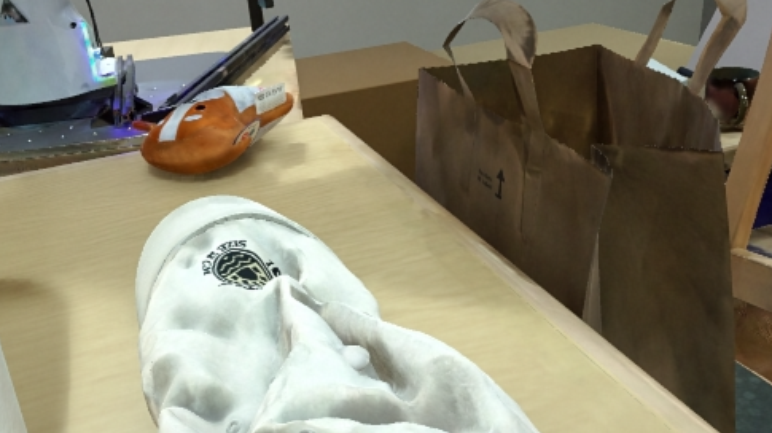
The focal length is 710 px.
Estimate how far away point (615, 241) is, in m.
0.471
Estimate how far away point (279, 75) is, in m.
1.125
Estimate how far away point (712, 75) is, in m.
1.515
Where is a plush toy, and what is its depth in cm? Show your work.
Pixel: (217, 110)
Opposite edges: (154, 165), (284, 85)
Size in the image = √((284 - 154)² + (165 - 85)²) = 153 px
Physical size ≈ 13.7 cm
Distance from the camera = focal length · physical size / size in the image = 710 · 13.7 / 153 = 63.6 cm
